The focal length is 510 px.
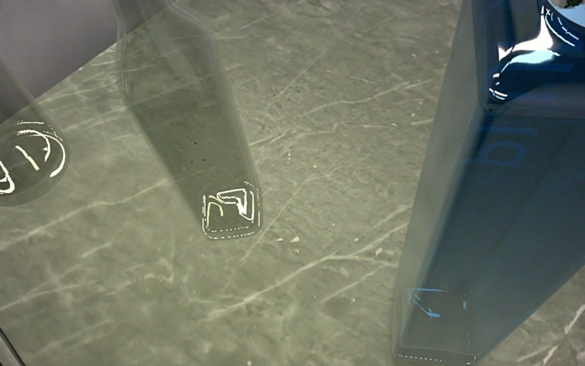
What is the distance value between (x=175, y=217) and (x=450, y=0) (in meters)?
0.366

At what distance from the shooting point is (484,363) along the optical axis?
1.160 ft

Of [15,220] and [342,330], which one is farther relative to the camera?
[15,220]

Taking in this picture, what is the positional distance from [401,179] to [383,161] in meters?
0.024

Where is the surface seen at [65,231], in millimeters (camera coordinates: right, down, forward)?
(-197, 42, 439)

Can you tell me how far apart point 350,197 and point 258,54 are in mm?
194

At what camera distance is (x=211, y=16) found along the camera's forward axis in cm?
56.2

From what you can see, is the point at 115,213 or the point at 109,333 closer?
the point at 109,333

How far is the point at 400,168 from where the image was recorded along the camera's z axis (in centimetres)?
44.0

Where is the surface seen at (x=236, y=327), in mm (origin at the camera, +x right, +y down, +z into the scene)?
(-42, 109, 382)

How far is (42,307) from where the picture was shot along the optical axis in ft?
1.329

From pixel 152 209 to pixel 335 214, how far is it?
16.0 cm

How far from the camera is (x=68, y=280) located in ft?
1.361

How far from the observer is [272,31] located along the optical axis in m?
0.541

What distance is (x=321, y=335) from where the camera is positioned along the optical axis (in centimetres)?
37.3

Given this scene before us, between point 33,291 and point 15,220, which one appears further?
point 15,220

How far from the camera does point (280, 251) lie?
1.348 ft
